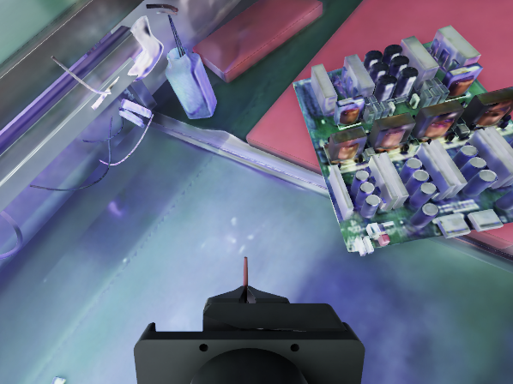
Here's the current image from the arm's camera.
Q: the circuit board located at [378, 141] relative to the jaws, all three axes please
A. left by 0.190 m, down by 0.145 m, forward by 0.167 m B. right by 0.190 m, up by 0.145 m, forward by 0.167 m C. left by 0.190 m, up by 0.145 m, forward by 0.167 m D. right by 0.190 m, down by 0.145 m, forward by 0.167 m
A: B
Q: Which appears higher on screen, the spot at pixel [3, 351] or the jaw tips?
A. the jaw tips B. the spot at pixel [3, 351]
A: A
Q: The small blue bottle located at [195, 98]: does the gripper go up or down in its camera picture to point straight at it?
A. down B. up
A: B
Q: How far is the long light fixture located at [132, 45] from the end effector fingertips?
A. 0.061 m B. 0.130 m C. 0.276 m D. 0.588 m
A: C
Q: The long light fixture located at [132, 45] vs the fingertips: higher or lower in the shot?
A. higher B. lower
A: A
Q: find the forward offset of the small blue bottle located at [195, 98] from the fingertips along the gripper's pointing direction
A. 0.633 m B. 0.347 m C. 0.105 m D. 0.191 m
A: B
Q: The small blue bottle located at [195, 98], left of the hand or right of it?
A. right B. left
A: B
